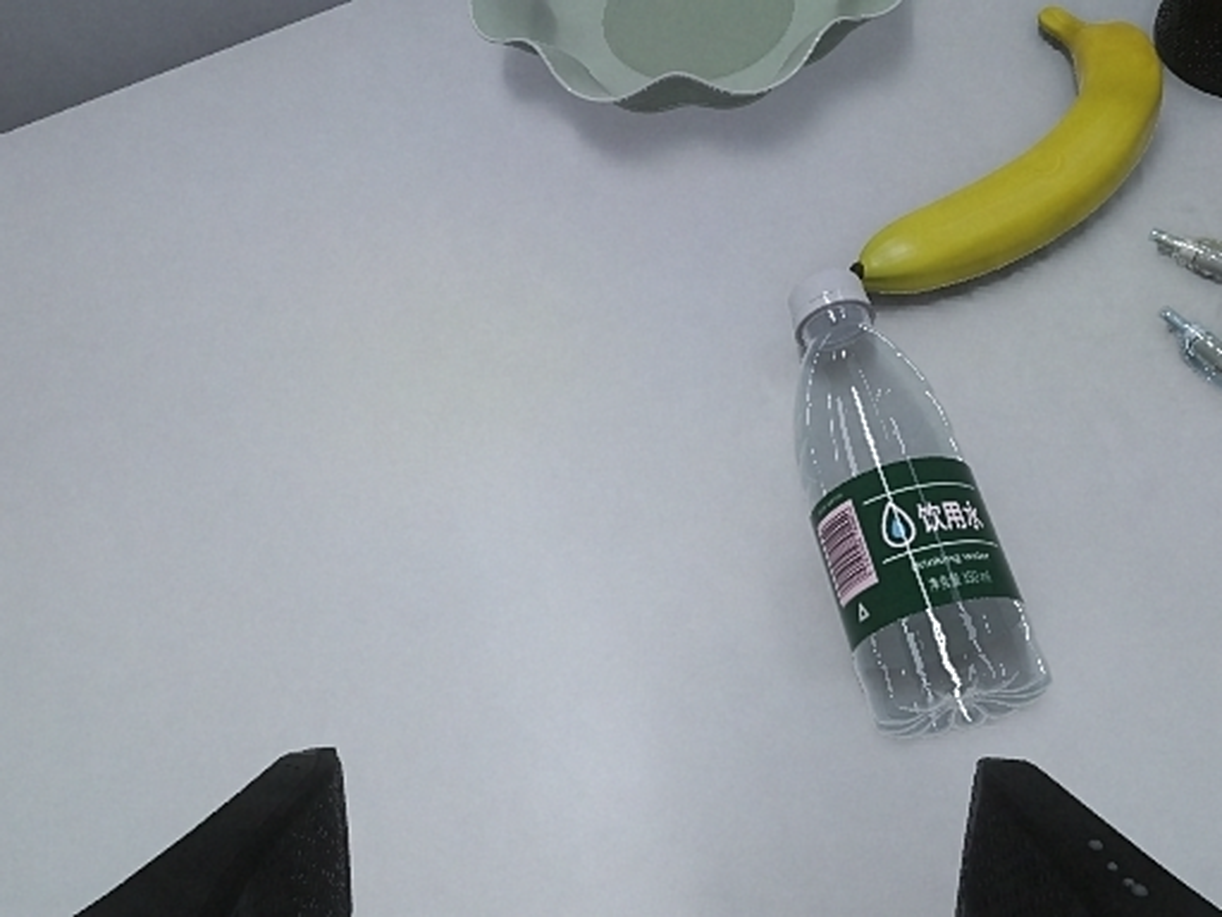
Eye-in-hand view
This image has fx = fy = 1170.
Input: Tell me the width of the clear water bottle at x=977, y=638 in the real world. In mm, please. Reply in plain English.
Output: The clear water bottle at x=977, y=638: about 58 mm.
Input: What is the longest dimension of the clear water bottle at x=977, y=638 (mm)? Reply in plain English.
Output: 167 mm or so.
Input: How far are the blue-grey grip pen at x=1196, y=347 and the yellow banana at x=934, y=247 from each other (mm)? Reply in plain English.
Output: Somewhere around 109 mm.
